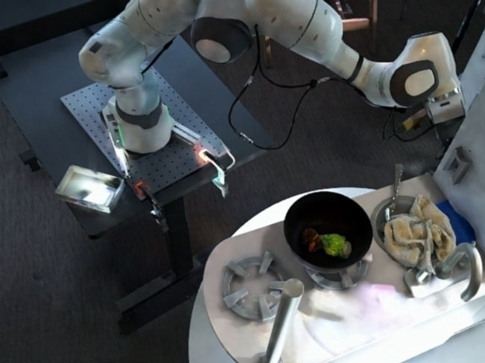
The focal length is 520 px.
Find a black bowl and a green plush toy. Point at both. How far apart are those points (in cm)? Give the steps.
Black bowl: at (343, 210), depth ≈ 104.7 cm
Green plush toy: at (334, 246), depth ≈ 100.5 cm
Difference in the image plane ≈ 7.4 cm
Depth difference = 104.7 − 100.5 = 4.2 cm
Distance = √(difference in the image plane² + depth difference²) = √(7.4² + 4.2²) = 8.5 cm
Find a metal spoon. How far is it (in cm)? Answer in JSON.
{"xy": [392, 211], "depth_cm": 113.9}
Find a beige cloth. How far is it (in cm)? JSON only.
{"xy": [414, 235], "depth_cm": 105.7}
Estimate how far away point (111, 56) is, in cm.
114.3
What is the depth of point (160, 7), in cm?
100.5
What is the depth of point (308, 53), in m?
1.013
